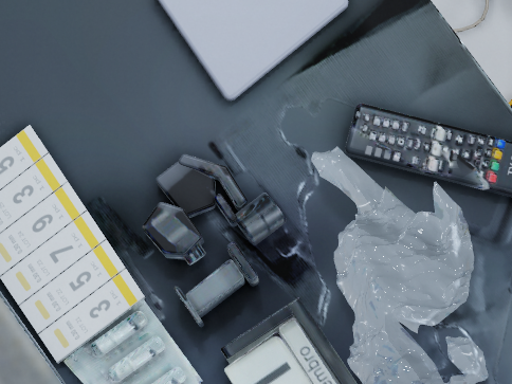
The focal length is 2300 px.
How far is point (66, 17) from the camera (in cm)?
201.5
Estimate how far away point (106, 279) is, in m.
1.974
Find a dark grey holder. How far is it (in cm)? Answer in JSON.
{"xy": [196, 183], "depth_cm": 197.0}
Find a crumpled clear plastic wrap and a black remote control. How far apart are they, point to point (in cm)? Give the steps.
Crumpled clear plastic wrap: pixel (425, 284), depth ≈ 194.2 cm
Black remote control: pixel (437, 146), depth ≈ 195.7 cm
Gap across the image ≈ 11.7 cm
Depth gap = 195.7 - 194.2 = 1.5 cm
Distance = sqrt(gap across the image^2 + depth gap^2) = sqrt(11.7^2 + 1.5^2) = 11.8 cm
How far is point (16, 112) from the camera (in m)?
2.008
